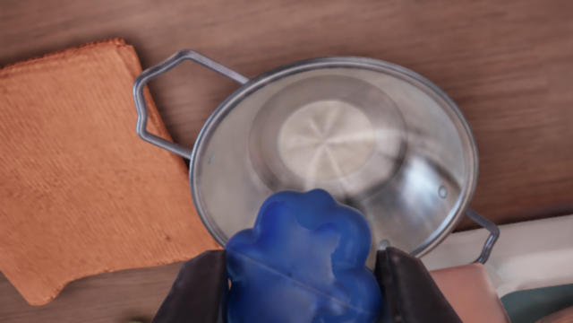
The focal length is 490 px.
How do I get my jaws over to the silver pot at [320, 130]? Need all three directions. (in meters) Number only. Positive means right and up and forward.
(+0.009, +0.017, +0.061)
